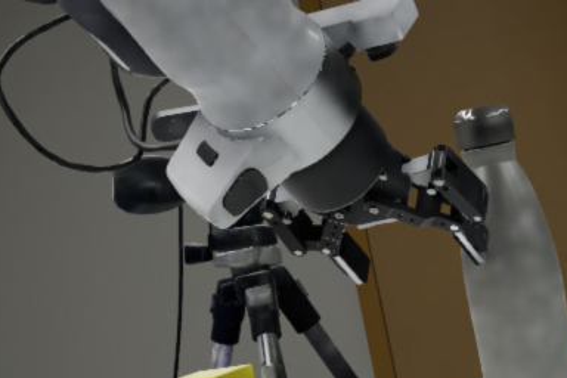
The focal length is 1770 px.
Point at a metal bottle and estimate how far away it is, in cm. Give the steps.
Position in the image: (521, 279)
Opposite edges: (469, 308), (564, 290)
Span in pixels = √((564 - 469)² + (308 - 290)²) = 97 px
True span ≈ 6.9 cm
Depth = focal length × true span / span in pixels = 1770 × 6.9 / 97 = 125.9 cm
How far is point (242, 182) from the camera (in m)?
1.072
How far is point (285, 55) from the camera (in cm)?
103.3
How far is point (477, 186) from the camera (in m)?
1.156
